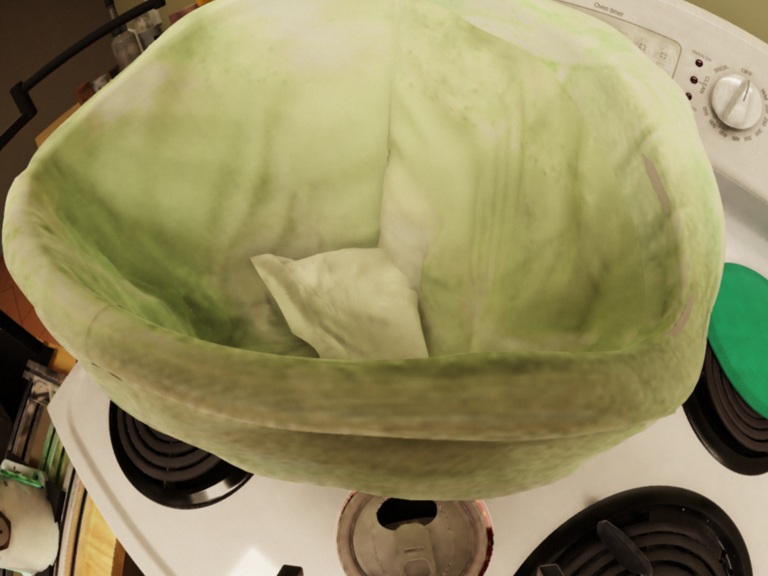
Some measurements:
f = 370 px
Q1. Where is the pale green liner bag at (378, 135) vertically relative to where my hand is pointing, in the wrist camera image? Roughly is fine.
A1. up 9 inches

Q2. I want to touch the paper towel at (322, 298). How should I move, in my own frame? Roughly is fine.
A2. left 3 inches, up 5 inches, forward 5 inches

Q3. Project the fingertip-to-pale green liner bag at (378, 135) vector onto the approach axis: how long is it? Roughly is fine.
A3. 3 inches

